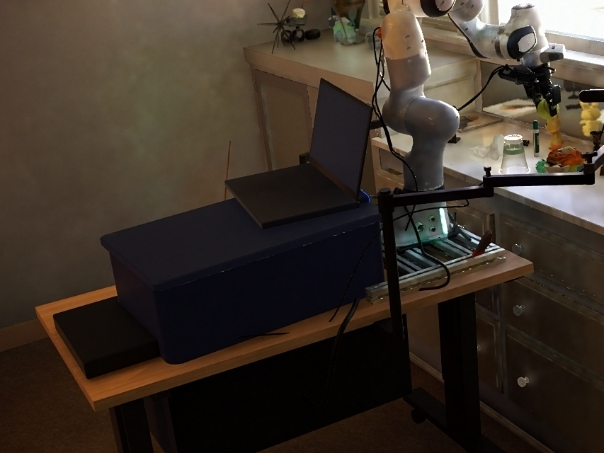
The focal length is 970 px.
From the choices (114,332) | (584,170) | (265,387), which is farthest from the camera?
(265,387)

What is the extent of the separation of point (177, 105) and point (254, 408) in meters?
2.08

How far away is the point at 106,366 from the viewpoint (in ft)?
7.44

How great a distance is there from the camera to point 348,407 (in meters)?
2.68

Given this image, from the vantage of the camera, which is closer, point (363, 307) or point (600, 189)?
point (363, 307)

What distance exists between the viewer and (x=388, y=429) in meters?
3.33

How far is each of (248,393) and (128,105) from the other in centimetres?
203.6

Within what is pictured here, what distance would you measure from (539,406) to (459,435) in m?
0.27

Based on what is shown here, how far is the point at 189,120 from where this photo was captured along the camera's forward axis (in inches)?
171.45

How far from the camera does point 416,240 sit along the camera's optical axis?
8.890ft

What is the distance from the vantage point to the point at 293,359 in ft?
8.37

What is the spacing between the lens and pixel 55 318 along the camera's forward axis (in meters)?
2.49

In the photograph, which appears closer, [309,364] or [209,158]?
[309,364]

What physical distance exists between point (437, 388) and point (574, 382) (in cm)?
75.9

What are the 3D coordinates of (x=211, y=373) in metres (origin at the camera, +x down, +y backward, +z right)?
(0.343, -2.273, -0.212)

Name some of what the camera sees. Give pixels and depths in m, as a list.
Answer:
- metal starburst ornament (282, 23): 4.144 m
- brownish glass vessel (351, 22): 4.071 m
- flat black box (85, 329): 2.403 m

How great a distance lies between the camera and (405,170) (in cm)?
270.2

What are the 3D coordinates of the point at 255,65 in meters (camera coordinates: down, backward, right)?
(-0.720, -4.350, -0.209)
